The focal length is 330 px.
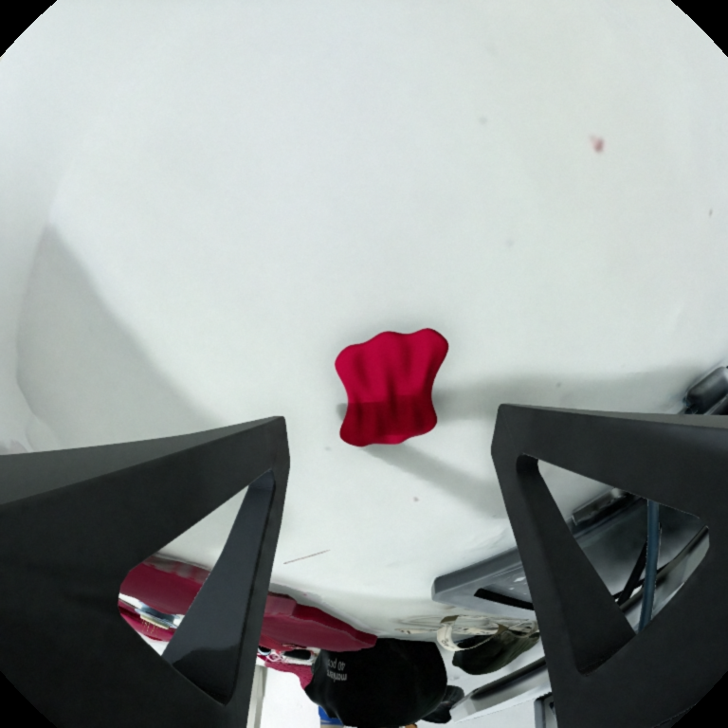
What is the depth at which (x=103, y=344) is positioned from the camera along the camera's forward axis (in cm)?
8.1

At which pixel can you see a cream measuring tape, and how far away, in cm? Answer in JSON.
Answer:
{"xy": [444, 639], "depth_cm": 17.9}

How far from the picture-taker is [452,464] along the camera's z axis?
4.13 inches

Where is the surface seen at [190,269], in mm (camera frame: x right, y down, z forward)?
(-42, -23, 70)

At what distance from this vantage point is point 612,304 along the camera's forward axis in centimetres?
7.2

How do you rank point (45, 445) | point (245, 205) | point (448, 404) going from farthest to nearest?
point (45, 445) > point (448, 404) > point (245, 205)

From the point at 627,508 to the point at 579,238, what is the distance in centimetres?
13.6

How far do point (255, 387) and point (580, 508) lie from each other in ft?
0.517

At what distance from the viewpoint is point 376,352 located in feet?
0.243

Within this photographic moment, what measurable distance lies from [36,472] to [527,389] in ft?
0.340

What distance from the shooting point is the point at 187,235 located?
66 mm

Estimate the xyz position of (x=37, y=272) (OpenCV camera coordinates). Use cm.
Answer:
(-10.8, -3.0, 6.7)

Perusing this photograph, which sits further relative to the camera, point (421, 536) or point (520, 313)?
point (421, 536)

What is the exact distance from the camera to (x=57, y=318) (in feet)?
0.249

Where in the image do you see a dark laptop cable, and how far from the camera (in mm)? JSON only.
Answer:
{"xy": [652, 516], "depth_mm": 65}

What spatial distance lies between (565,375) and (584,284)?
2.9 centimetres

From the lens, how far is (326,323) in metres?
0.078

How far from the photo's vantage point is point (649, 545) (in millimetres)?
60

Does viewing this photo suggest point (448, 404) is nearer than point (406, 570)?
Yes

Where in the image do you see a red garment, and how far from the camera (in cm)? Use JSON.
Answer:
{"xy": [279, 634], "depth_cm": 22.8}
